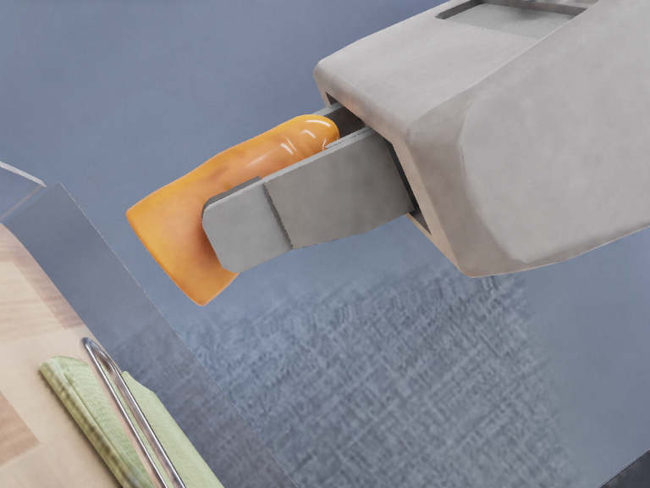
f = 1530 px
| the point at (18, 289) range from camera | 514 mm |
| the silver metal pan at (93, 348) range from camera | 410 mm |
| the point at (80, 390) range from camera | 454 mm |
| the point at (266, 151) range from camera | 388 mm |
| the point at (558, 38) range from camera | 301 mm |
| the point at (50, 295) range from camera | 557 mm |
